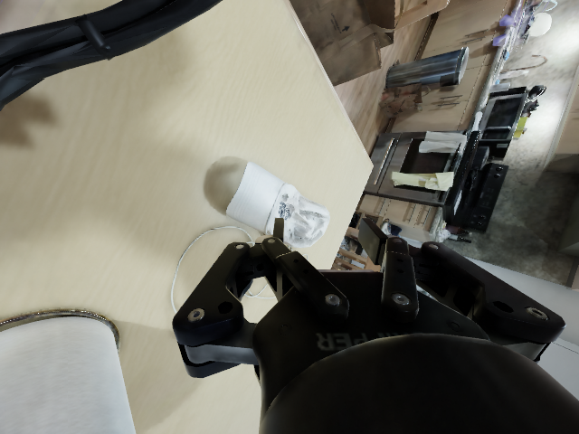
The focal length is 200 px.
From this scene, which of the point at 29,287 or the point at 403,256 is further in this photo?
the point at 29,287

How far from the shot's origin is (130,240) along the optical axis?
0.868 feet

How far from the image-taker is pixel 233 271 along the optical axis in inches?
3.79

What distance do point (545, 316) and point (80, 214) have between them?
0.368 metres

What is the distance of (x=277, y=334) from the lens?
0.217ft

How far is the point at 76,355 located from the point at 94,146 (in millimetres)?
218

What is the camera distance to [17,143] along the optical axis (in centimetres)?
18.4

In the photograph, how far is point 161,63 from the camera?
0.789ft

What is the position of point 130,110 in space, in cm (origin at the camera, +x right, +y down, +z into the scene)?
(-18.9, -12.6, 23.2)

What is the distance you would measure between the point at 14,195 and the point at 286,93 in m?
0.391

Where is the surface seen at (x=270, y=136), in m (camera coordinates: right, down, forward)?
(-0.036, -0.157, 0.380)

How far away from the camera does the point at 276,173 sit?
0.413 metres

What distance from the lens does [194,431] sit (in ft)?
1.438

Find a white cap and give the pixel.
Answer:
[302,225]

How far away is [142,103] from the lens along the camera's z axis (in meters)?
0.238

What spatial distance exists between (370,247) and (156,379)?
1.442 ft

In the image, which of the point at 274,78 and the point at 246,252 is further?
the point at 274,78

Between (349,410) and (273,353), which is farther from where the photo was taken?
(273,353)
